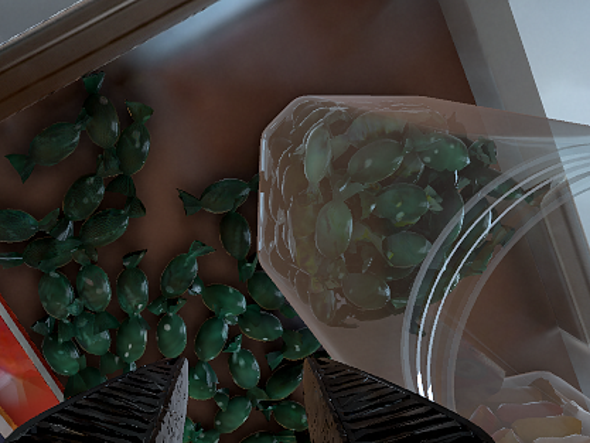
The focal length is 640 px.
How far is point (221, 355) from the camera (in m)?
0.38
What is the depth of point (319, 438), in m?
0.14
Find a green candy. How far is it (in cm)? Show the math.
Pixel: (79, 204)
Edges: (68, 189), (95, 209)
Size in pixels = √((95 − 68)² + (209 − 189)²) = 34 px
Actual size ≈ 1.7 cm
Distance = focal length × actual size / size in pixels = 640 × 1.7 / 34 = 32.0 cm
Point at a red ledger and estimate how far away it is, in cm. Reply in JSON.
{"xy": [6, 347], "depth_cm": 32.9}
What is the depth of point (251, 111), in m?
0.34
